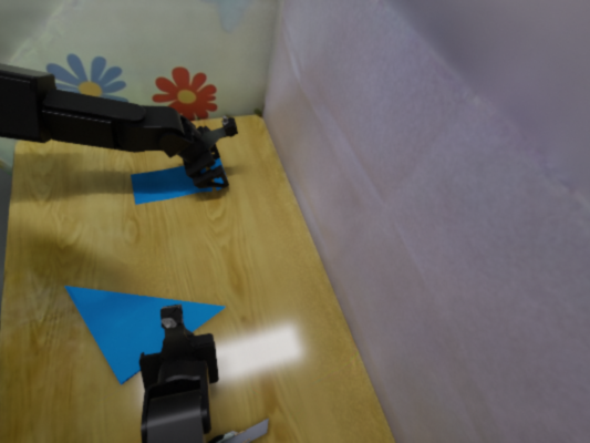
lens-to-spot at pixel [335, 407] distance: 0.557 m
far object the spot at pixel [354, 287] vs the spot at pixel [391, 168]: the spot at pixel [354, 287]
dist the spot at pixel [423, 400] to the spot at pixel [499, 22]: 0.441 m
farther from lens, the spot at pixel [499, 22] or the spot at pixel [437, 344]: the spot at pixel [437, 344]
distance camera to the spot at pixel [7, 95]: 0.469 m
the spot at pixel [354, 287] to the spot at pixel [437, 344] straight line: 0.189 m
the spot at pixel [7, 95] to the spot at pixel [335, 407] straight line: 0.713 m
